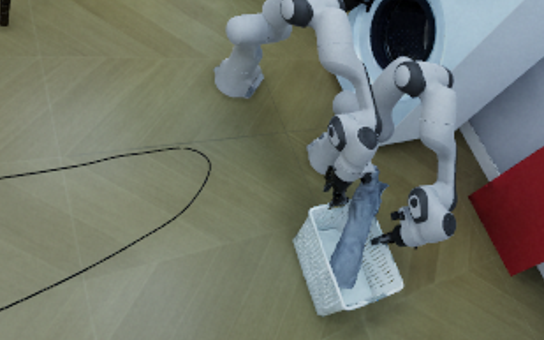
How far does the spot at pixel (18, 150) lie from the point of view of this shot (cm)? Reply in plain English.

Estimated at 154 centimeters.

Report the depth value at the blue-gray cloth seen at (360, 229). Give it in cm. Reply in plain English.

Depth: 150 centimeters.

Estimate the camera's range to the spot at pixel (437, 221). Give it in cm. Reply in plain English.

Somewhere near 130 centimeters.

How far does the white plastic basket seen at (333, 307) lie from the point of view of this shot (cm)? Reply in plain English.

About 147 centimeters from the camera.

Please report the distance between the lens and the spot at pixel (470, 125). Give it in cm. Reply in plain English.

229 centimeters from the camera.

